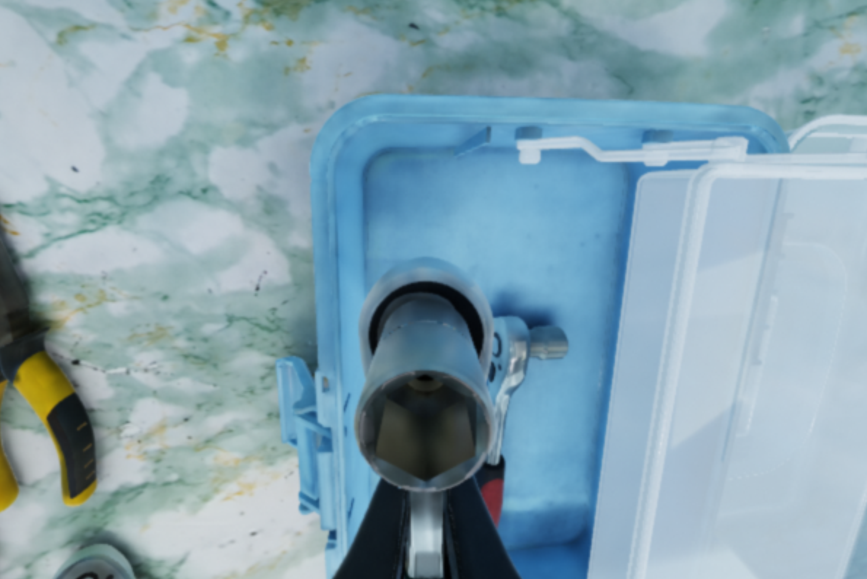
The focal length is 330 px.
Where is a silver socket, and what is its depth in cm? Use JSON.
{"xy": [442, 388], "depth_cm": 5.2}
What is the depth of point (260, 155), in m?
0.162
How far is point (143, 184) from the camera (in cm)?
15.9
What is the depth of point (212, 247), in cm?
16.8
